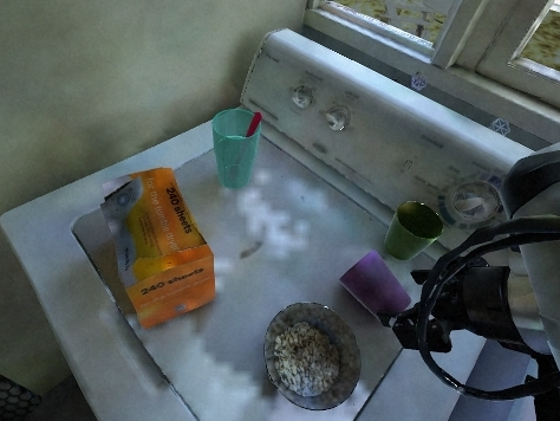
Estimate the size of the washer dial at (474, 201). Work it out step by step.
Real size ≈ 6.1 cm
Edges: (474, 182), (474, 218)
Apparent size = 218 - 182 = 36 px
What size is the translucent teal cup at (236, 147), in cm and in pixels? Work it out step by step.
Real size ≈ 15.5 cm
Edges: (236, 108), (236, 188)
Apparent size = 188 - 108 = 80 px
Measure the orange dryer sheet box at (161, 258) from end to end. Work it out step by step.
Real size ≈ 21.3 cm
Edges: (126, 175), (185, 312)
Apparent size = √((185 - 126)² + (312 - 175)²) = 149 px
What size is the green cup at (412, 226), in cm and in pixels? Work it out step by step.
Real size ≈ 10.4 cm
Edges: (388, 251), (431, 208)
Apparent size = √((431 - 388)² + (251 - 208)²) = 61 px
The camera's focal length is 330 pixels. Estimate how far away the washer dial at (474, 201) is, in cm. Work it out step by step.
Distance = focal length · real size / apparent size = 330 · 6.1 / 36 = 55.9 cm
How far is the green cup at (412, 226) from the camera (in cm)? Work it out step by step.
Distance = focal length · real size / apparent size = 330 · 10.4 / 61 = 56.3 cm
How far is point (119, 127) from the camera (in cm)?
71.3
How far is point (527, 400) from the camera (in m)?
0.445
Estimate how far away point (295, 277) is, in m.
0.532
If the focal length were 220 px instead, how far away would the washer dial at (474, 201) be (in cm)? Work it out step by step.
Distance = focal length · real size / apparent size = 220 · 6.1 / 36 = 37.3 cm
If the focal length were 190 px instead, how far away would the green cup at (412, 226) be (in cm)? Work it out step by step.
Distance = focal length · real size / apparent size = 190 · 10.4 / 61 = 32.4 cm
